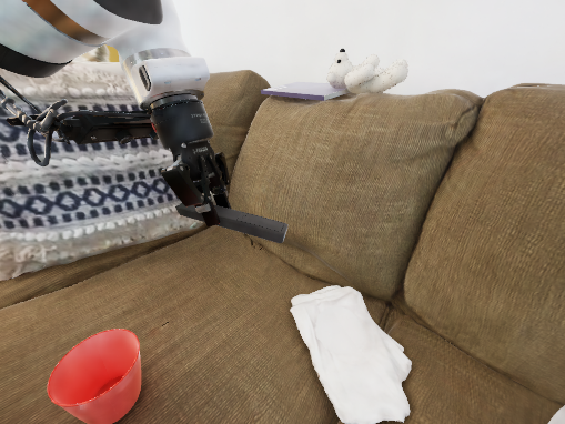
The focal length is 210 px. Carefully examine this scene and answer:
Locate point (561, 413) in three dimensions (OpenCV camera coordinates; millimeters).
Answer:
(286, 207, 221)

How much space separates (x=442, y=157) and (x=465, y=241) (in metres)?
0.160

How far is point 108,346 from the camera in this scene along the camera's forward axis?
0.894 ft

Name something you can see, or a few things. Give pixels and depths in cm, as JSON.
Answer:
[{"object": "white folded cloth", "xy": [333, 320], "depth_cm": 37.8}, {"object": "white teddy bear", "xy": [379, 78], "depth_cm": 47.9}, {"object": "red cup", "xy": [113, 361], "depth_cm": 28.2}, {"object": "purple book", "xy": [326, 90], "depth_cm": 54.0}]

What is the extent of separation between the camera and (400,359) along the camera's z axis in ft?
1.068

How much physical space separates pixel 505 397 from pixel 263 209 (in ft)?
1.666

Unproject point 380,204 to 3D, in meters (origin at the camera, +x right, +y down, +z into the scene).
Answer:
(0.192, -0.014, 0.421)

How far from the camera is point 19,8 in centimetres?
17.2

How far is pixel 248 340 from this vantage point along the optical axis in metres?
0.358

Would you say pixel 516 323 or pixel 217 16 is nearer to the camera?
pixel 516 323

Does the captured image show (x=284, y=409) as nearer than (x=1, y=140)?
Yes

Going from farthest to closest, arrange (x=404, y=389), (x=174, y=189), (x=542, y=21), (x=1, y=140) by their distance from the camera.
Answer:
(x=542, y=21) > (x=1, y=140) > (x=404, y=389) > (x=174, y=189)

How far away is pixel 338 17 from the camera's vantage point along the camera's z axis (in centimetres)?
66.1

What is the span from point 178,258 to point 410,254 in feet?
1.718

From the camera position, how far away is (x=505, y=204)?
0.319 meters

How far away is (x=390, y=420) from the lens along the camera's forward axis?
0.271 m

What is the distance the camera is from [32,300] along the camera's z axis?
40.3 centimetres

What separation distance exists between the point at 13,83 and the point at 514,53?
99.1 cm
